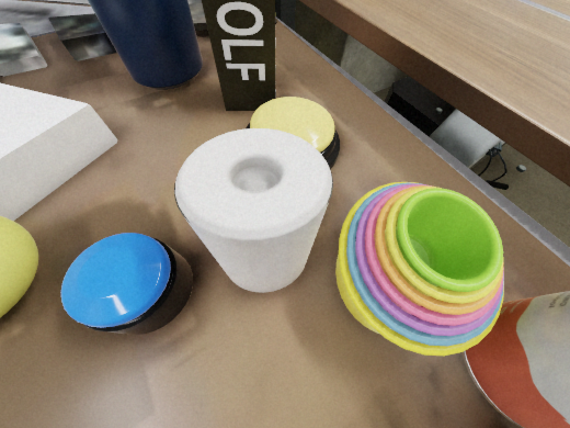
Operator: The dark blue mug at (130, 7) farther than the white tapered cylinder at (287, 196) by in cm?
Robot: 10.0
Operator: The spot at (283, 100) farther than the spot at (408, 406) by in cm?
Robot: 6.4
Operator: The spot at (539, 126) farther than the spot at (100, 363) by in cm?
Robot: 2.6
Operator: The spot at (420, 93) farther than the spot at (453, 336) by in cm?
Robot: 107.9
